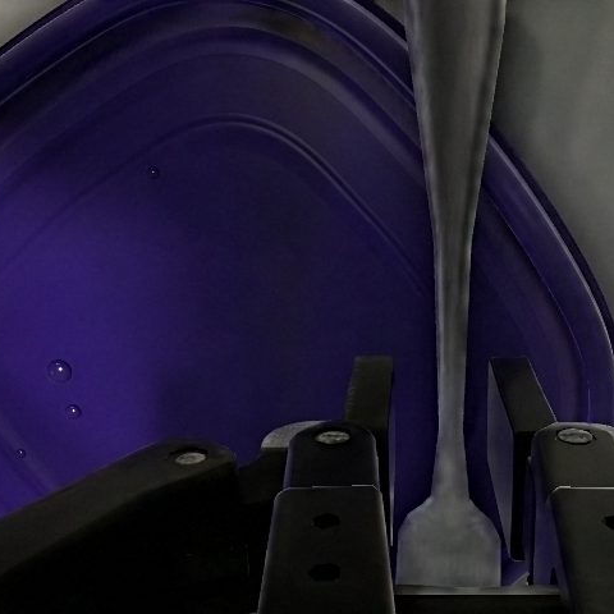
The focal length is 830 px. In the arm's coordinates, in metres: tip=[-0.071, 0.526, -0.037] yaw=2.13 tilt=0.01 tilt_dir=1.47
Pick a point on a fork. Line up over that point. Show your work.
Fork: pixel (470, 58)
Going straight down, the gripper lands at: (435, 342)
Offset right in the picture ≈ 0.006 m
Offset up in the picture ≈ 0.064 m
Picture right, in the arm's axes = (cos(yaw), sin(yaw)) = (cos(2.13), sin(2.13)) = (-0.531, 0.848)
Picture up, in the arm's axes = (-sin(yaw), cos(yaw)) = (-0.848, -0.531)
Move = offset right × picture right + offset up × picture up = 0.006 × (-0.531, 0.848) + 0.064 × (-0.848, -0.531) = (-0.057, -0.029) m
Target = tip + move = (-0.071, 0.526) + (-0.057, -0.029) = (-0.128, 0.497) m
Distance to move = √((-0.057)² + (-0.029)²) = 0.064 m
Lined up already (within 0.02 m)? 0.064 ≥ 0.02, so no
